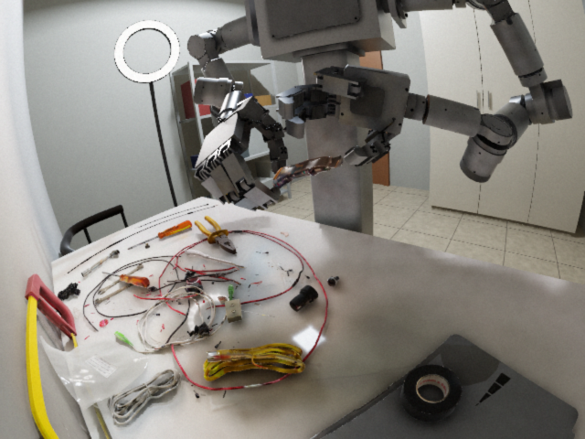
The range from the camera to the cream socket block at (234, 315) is 421 mm.
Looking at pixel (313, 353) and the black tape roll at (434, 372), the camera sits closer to the black tape roll at (434, 372).
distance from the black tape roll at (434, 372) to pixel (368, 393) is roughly 80 mm
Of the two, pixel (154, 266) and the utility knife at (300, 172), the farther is pixel (154, 266).
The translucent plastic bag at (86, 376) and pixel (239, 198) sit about 361 mm from each other.
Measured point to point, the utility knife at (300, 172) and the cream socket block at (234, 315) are 244 mm apart.
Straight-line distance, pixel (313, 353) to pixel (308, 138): 519 mm.
